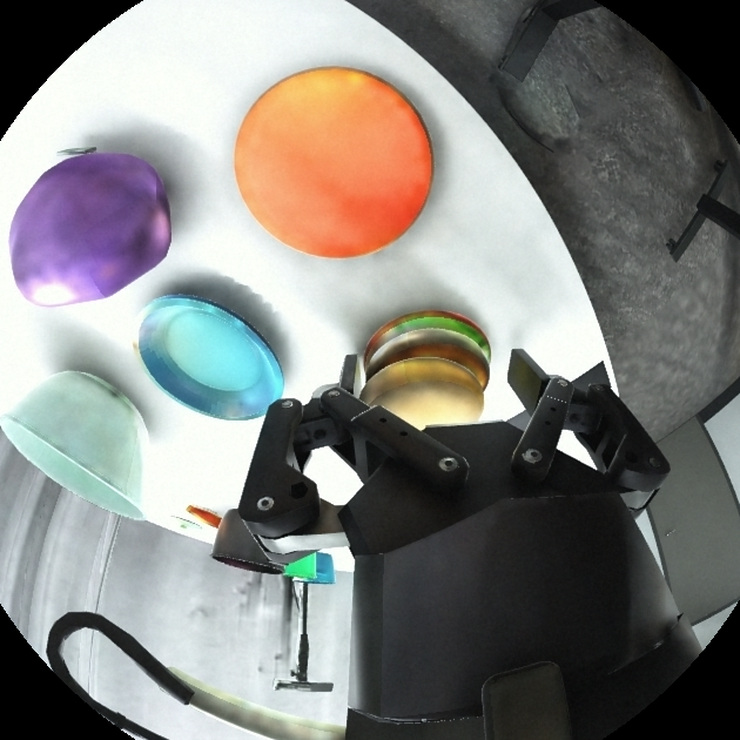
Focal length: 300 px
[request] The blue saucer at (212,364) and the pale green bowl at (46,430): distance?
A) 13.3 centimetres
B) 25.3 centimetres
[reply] A
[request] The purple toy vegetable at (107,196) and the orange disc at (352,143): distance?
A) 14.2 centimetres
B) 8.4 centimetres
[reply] B
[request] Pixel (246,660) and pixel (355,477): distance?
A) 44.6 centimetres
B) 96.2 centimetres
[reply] B
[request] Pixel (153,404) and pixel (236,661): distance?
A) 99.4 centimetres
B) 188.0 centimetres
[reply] A
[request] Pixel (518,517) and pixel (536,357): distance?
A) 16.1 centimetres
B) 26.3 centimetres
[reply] A
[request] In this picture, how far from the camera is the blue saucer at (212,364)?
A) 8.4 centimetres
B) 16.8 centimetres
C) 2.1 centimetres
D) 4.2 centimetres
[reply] B
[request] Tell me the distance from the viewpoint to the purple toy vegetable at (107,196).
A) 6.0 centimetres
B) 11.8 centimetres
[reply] A
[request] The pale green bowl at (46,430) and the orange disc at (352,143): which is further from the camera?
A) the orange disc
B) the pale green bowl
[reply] B
